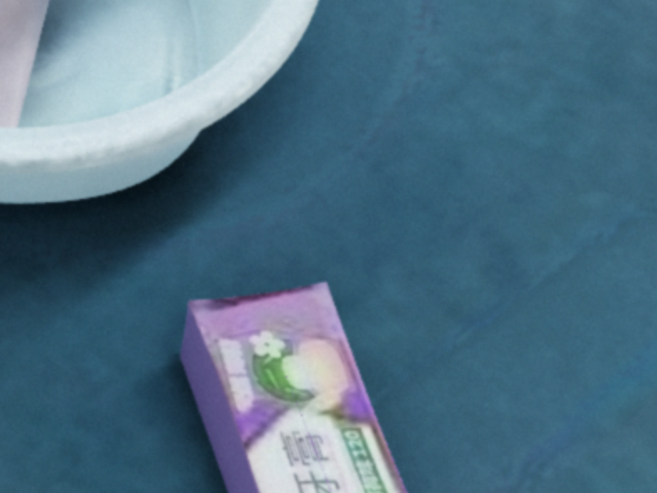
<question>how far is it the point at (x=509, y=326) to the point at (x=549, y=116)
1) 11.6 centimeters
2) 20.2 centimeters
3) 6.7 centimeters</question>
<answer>1) 11.6 centimeters</answer>
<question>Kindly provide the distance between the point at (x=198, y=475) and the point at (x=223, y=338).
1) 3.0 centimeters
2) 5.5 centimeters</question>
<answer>2) 5.5 centimeters</answer>
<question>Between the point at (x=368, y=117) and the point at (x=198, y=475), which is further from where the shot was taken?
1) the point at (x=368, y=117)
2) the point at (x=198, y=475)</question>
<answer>1) the point at (x=368, y=117)</answer>
